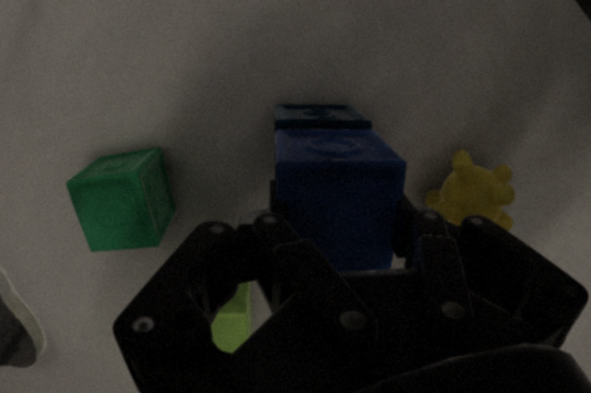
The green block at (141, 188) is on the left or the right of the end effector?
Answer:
left
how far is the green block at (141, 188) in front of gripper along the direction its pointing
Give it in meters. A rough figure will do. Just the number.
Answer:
0.03
